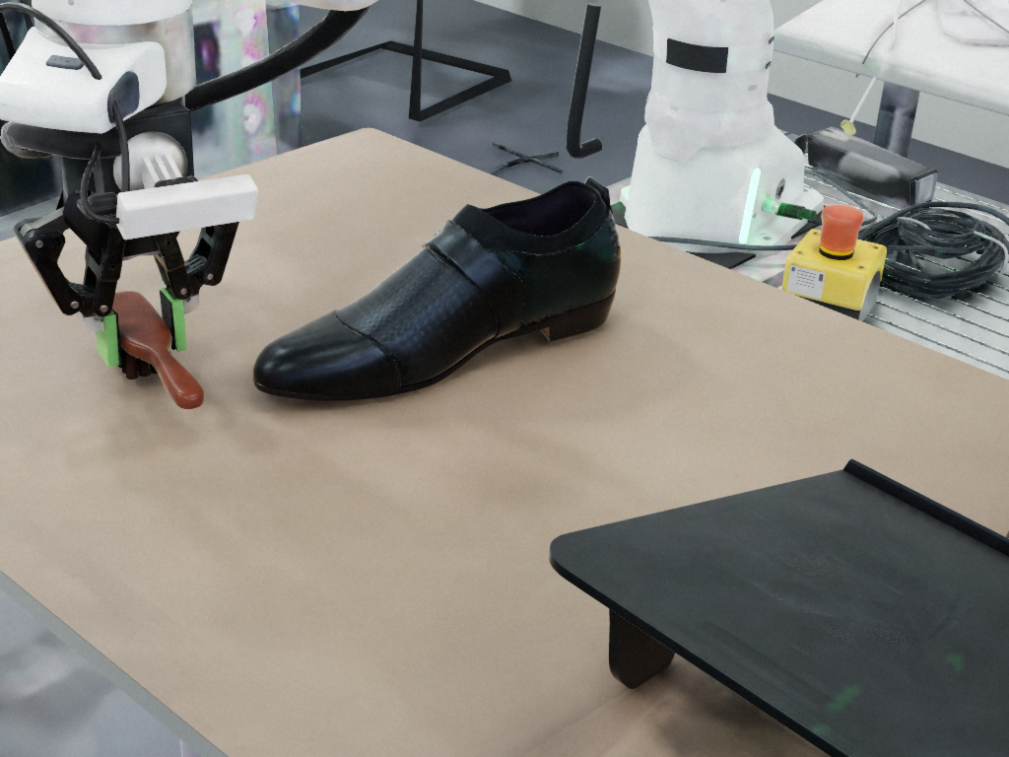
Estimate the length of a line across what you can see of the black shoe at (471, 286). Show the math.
Real span: about 26.1 cm
Endpoints: (255, 361), (618, 236)
Span in the image = sqrt((618 - 255)^2 + (361 - 236)^2) = 384 px
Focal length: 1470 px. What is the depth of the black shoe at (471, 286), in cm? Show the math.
Depth = focal length * real span / span in the image = 1470 * 26.1 / 384 = 99.9 cm
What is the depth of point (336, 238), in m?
1.155
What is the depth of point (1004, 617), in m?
0.654
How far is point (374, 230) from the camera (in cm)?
117.2
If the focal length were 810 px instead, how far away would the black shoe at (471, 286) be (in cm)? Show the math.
Depth = focal length * real span / span in the image = 810 * 26.1 / 384 = 55.1 cm
